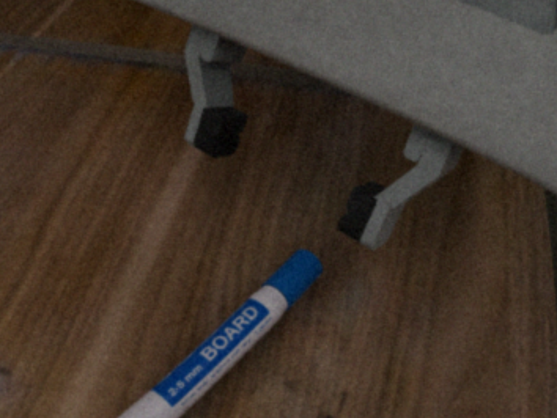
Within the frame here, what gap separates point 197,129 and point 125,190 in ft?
0.421

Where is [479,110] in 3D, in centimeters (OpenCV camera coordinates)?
(5.8, -2.7, 16.8)

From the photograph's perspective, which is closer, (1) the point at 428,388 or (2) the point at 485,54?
(2) the point at 485,54

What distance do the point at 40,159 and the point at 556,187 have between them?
0.302 metres

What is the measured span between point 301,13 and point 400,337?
6.54 inches

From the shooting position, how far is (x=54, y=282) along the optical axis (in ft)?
0.979

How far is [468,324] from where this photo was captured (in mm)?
294

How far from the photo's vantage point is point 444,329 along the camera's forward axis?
0.292 metres

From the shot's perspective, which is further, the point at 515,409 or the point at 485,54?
the point at 515,409

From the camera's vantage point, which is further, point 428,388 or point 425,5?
point 428,388

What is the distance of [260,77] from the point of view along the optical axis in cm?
42.6

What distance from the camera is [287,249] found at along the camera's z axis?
1.059 ft

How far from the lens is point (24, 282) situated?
0.297 meters

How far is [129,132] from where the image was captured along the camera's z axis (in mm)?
380

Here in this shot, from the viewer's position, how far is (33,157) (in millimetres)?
360

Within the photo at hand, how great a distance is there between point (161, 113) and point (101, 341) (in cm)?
17.3

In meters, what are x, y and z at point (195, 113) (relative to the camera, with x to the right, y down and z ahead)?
(-0.032, -0.037, 0.232)

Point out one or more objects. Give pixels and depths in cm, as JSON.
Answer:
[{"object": "marker", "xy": [205, 360], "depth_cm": 25.6}]
